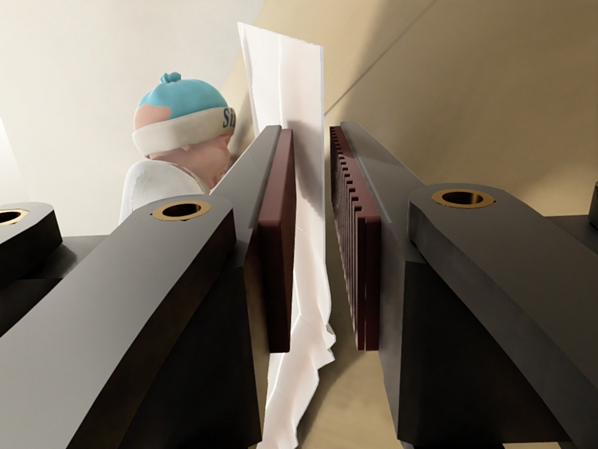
Find the distance between the surface at [407, 283] and the camera. 4.4 centimeters.
depth from camera for the surface at [412, 164] 17.0 centimeters.
Estimate depth: the surface at [274, 92]. 15.0 centimeters.
nearer the camera? the surface at [395, 372] or the surface at [167, 135] The surface at [395, 372].
Estimate depth: the surface at [269, 430]. 20.1 centimeters.
